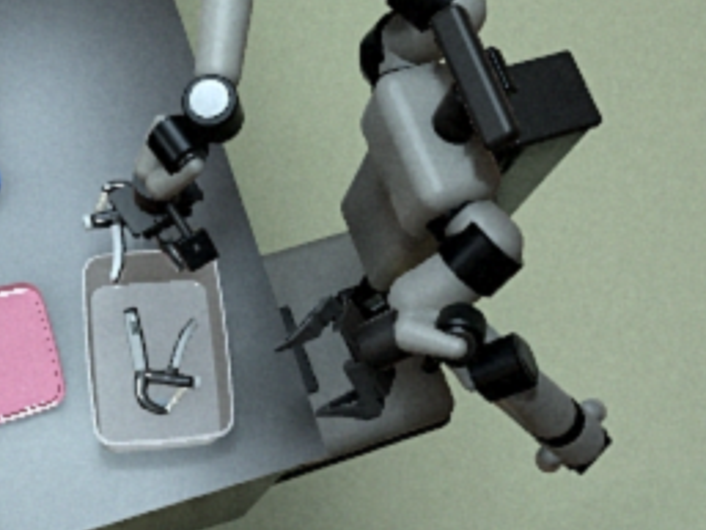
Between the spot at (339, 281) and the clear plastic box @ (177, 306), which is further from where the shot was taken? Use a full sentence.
Between the clear plastic box @ (177, 306) and the spot at (339, 281), the more distant from the lens is the spot at (339, 281).
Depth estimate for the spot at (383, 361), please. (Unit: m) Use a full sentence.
From the lens, the spot at (383, 361) is about 1.17 metres away.
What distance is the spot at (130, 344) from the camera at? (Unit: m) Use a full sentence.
The estimated depth of the spot at (130, 344) from the camera is 1.46 metres.
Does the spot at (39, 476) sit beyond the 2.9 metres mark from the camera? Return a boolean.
False
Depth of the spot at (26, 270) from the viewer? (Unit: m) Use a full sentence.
In this image, the depth of the spot at (26, 270) is roughly 1.49 metres.
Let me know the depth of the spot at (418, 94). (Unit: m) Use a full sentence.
From the viewpoint of this photo, the spot at (418, 94) is 1.37 metres away.
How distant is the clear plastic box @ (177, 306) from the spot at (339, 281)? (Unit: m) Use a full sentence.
In the real scene, the spot at (339, 281) and the clear plastic box @ (177, 306) are separated by 0.87 metres, point to point.
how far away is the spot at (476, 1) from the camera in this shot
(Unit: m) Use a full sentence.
The spot at (476, 1) sits 1.31 metres from the camera.
